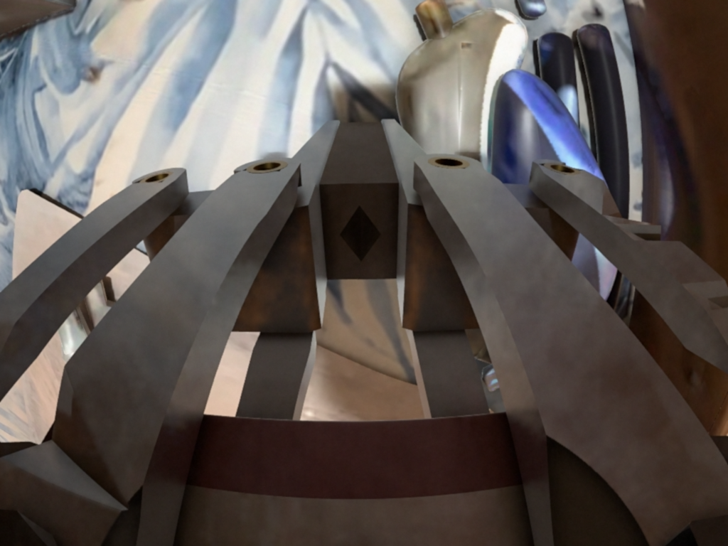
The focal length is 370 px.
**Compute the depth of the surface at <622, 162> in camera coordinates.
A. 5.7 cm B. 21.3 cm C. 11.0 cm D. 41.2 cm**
C. 11.0 cm

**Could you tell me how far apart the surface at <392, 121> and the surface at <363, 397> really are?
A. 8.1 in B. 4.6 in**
B. 4.6 in

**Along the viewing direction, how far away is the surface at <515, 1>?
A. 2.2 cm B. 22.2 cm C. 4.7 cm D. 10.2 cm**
D. 10.2 cm

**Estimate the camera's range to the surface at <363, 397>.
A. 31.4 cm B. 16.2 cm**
B. 16.2 cm

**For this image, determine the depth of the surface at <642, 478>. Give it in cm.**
1.1 cm

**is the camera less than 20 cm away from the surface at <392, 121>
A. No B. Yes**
B. Yes

